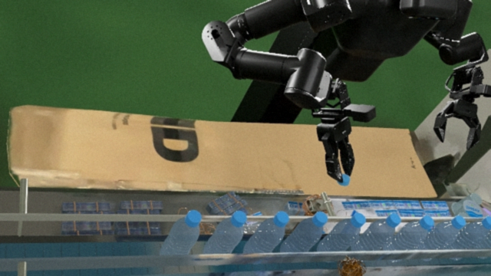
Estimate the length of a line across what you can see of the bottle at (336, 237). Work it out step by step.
Actual size ≈ 6.0 cm
Edges: (330, 231), (347, 248)
Size in the image = √((347 - 330)² + (248 - 231)²) = 24 px
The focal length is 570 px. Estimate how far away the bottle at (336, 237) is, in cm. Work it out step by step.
Distance from the camera = focal length · actual size / size in the image = 570 · 6.0 / 24 = 142.5 cm
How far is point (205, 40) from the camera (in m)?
1.481
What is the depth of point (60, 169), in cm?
162.5
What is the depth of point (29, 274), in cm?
120.6
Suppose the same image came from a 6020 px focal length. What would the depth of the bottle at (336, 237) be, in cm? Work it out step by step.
Distance from the camera = focal length · actual size / size in the image = 6020 · 6.0 / 24 = 1505.0 cm
